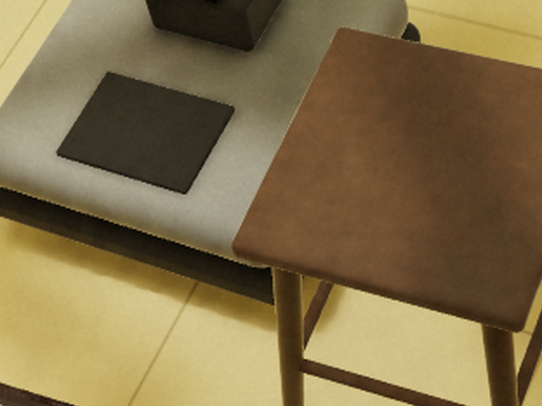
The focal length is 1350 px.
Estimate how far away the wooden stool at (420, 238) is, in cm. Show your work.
Real size ≈ 41.2 cm
Opposite edges: (373, 393), (478, 55)
Size in the image = sqrt((478 - 373)^2 + (393 - 55)^2) = 354 px
Distance from the camera = focal length * real size / size in the image = 1350 * 41.2 / 354 = 157.1 cm
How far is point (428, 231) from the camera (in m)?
1.387
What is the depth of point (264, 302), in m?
1.802
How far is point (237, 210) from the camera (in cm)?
171.5
